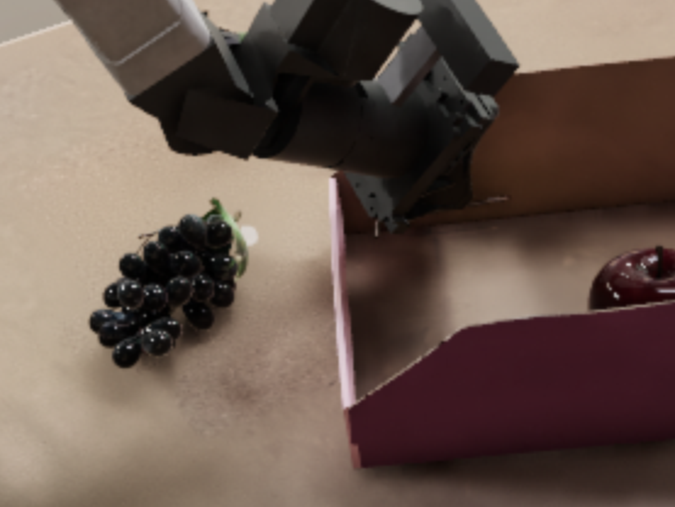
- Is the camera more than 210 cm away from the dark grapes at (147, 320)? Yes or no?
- No
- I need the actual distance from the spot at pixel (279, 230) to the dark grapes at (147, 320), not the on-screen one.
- 14 cm
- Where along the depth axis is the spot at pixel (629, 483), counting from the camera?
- 119 cm
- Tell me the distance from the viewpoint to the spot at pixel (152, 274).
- 131 cm
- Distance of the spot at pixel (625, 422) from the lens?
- 120 cm
